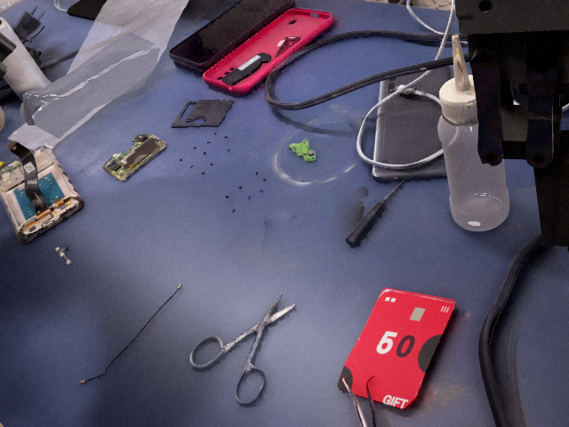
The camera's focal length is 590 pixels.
* **measured depth of point (219, 7) (millimeters):** 850
* **measured depth of point (156, 79) (millimeters):** 754
* **measured depth of point (380, 419) (millimeters):** 363
* **measured depth of the translucent grey bag at (110, 58) (millimeters):** 728
